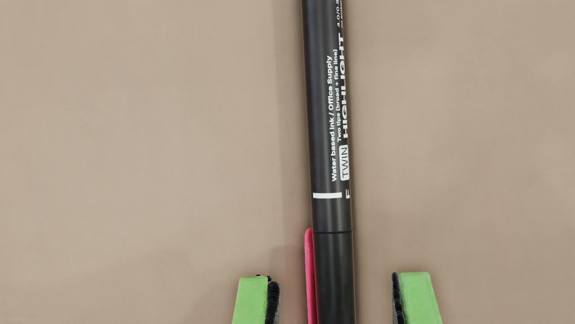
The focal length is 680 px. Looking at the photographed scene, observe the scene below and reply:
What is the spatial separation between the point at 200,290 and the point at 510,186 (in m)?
0.088

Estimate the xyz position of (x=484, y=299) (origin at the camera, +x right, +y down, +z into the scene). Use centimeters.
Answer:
(5.3, 3.7, 18.5)

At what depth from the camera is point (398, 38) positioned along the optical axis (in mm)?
180

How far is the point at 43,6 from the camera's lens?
0.184 m

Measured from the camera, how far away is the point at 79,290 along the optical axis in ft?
0.623

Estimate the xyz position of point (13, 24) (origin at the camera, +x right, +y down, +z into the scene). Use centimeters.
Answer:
(-7.4, -3.7, 18.5)

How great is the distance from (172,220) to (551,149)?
0.103 metres

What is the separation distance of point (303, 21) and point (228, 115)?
0.032 m

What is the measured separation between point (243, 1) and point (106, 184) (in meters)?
0.062

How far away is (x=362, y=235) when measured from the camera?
185 mm

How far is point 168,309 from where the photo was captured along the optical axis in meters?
0.189

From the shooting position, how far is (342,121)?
6.83 inches

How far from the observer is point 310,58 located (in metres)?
0.172

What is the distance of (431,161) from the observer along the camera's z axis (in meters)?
0.182
